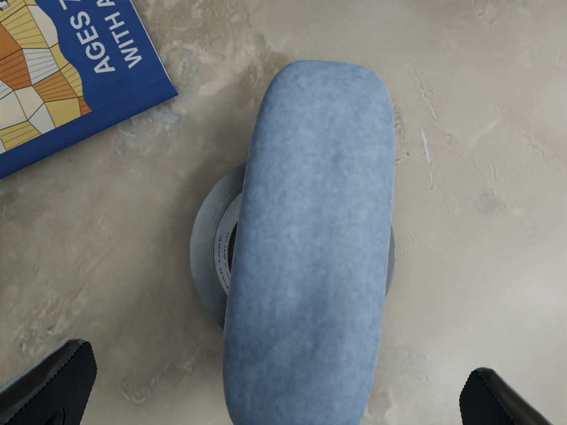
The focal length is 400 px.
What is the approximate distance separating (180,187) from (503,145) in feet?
0.653

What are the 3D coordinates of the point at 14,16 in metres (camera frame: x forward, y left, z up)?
(0.226, 0.152, 0.111)

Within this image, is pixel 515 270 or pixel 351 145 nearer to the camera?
pixel 351 145

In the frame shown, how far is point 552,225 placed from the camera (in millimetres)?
236

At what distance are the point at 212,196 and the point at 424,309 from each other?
137mm

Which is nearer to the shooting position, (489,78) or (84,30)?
(84,30)

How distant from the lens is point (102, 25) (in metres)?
0.230

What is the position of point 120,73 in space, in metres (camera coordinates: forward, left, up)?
(0.229, 0.093, 0.080)

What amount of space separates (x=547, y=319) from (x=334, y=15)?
0.740ft

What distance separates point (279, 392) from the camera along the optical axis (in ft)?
0.485

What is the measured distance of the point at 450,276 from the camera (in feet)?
0.764

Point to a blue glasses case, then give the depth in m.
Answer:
[289,336], 0.149 m

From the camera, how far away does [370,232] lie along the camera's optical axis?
155 mm

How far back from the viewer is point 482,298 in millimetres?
231

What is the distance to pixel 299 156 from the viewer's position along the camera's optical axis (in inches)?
6.25

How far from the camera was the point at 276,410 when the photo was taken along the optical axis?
5.83 inches

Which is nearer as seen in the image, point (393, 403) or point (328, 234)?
point (328, 234)

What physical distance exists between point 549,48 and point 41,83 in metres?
0.309
